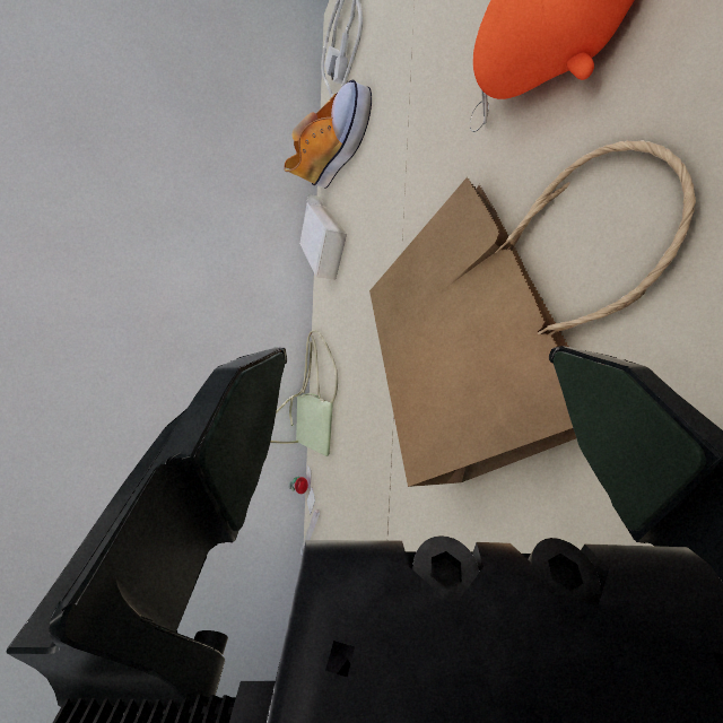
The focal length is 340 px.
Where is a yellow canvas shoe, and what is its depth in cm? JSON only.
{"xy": [315, 136], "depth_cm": 56.5}
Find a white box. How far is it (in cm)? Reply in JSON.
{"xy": [325, 236], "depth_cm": 57.0}
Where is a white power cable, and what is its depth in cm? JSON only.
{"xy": [340, 76], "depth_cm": 59.6}
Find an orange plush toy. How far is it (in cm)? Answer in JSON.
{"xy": [504, 63], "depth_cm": 22.3}
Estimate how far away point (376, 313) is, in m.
0.35
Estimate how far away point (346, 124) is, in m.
0.51
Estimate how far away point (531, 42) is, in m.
0.20
